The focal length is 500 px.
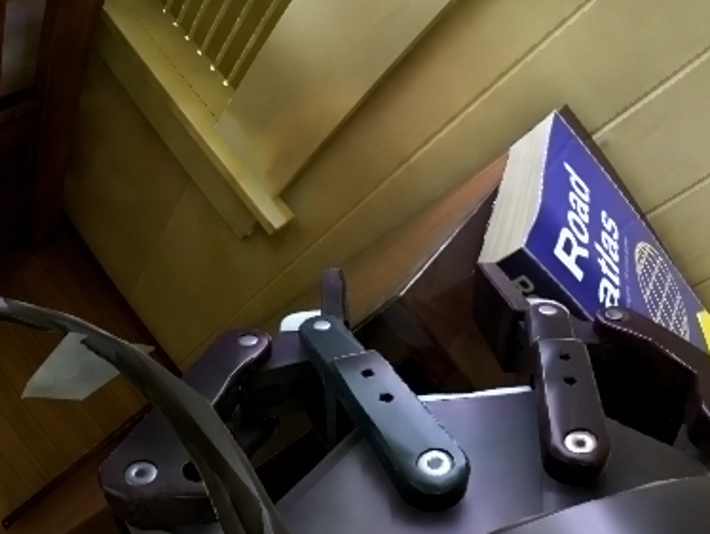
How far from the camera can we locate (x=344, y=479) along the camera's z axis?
0.078 m

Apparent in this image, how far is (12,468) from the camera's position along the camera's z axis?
32.78 inches

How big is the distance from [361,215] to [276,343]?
1.447ft

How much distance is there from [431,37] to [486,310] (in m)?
0.330

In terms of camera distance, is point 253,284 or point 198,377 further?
point 253,284

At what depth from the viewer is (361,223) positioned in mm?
566

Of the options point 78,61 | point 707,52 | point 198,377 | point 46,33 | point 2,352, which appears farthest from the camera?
point 2,352

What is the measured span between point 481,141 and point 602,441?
393 millimetres

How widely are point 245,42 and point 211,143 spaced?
143 mm

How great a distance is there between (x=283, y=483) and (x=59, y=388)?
1.064 feet

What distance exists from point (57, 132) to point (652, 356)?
0.880m

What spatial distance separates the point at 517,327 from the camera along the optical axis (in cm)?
13.6

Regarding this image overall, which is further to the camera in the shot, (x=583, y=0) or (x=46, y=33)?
(x=46, y=33)

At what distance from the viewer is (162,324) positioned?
1055 millimetres

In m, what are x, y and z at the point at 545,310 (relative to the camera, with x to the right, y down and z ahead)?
(0.051, 0.012, 0.126)

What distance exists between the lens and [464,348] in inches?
6.84

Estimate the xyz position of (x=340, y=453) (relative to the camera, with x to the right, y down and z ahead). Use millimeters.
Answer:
(-2, 33, 86)

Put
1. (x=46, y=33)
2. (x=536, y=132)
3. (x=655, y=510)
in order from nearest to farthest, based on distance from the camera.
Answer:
(x=655, y=510), (x=536, y=132), (x=46, y=33)

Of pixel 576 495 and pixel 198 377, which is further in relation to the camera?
pixel 198 377

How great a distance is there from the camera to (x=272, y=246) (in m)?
0.681

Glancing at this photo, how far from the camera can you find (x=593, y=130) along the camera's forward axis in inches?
14.47

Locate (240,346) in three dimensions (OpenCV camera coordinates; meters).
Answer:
(-0.027, 0.019, 0.114)

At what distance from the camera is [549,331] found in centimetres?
11.6
